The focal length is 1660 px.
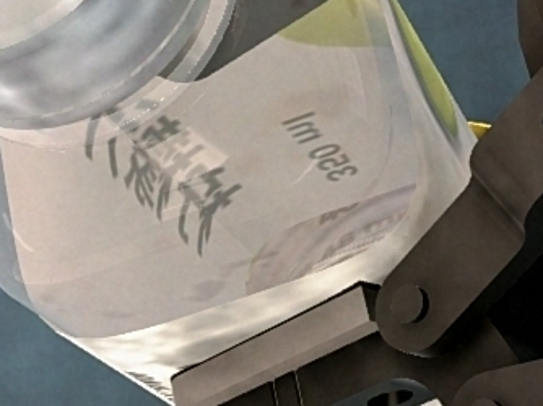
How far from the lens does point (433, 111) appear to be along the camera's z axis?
0.790ft

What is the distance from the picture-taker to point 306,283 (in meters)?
0.216

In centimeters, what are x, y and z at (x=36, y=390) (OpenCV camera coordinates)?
(-5.9, 4.7, 41.2)

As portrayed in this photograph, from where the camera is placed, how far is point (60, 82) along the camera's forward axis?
0.176m

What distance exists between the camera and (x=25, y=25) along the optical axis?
16.9cm

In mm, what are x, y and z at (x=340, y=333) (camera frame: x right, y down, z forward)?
(9, 17, 219)

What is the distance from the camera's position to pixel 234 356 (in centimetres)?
23.0

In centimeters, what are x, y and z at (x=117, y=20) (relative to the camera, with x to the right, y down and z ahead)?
(-1.6, -1.9, 17.3)

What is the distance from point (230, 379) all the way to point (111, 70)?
66 millimetres

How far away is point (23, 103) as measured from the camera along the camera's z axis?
0.179 metres

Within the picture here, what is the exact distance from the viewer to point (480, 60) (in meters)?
0.402

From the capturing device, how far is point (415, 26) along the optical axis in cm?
41.2

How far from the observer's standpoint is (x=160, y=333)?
221 mm
